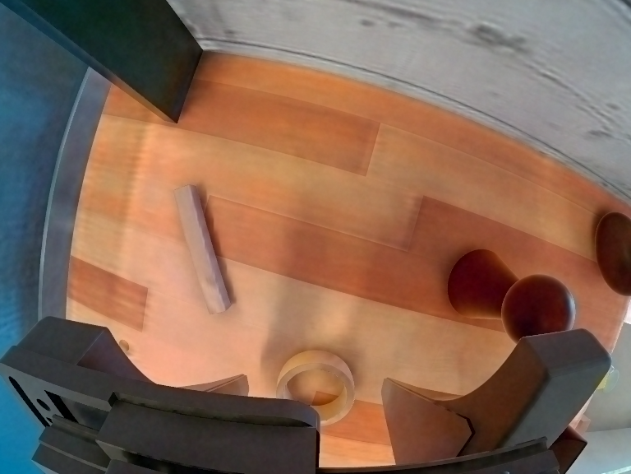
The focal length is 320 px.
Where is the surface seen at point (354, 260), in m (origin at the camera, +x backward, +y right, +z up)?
(-0.163, 0.020, -0.012)

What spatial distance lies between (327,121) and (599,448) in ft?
1.566

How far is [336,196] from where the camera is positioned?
0.161m

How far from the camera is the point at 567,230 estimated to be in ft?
0.525

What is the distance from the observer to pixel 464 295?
148mm

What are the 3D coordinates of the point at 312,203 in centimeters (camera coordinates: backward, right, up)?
(-16.1, -0.1, 1.7)

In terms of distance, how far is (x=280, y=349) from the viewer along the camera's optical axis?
6.60 inches

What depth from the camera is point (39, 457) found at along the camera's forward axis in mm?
28

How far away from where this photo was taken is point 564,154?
14.3 centimetres

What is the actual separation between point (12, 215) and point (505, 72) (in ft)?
0.993

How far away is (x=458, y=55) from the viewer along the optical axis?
0.334 feet

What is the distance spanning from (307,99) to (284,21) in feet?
0.160

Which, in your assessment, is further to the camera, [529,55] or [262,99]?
[262,99]

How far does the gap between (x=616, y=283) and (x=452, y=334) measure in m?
0.115

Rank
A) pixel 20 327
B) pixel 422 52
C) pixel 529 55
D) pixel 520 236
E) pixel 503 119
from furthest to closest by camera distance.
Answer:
pixel 20 327 > pixel 520 236 > pixel 503 119 > pixel 422 52 > pixel 529 55

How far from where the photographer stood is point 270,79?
0.514 ft
